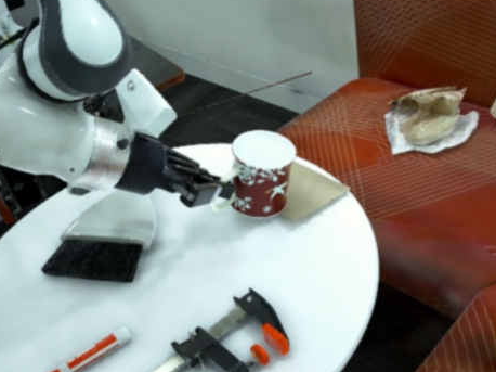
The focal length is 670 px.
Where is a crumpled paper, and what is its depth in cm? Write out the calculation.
Location: (429, 126)
Edges: (386, 126), (479, 114)
Span in pixels = sqrt((479 - 386)^2 + (126 - 114)^2) = 94 px
Physical span ≈ 21.3 cm
Distance = focal length * physical span / span in pixels = 670 * 21.3 / 94 = 151.8 cm
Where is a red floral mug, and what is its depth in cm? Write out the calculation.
Location: (255, 151)
Edges: (246, 215), (262, 130)
Span in pixels = sqrt((262 - 246)^2 + (215 - 130)^2) = 86 px
Physical span ≈ 12.7 cm
Distance = focal length * physical span / span in pixels = 670 * 12.7 / 86 = 98.9 cm
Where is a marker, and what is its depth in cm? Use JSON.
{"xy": [78, 360], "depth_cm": 81.5}
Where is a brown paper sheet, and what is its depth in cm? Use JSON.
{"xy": [308, 183], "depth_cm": 102.9}
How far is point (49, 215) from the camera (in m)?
1.091
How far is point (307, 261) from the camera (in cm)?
90.4
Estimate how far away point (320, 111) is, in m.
1.713
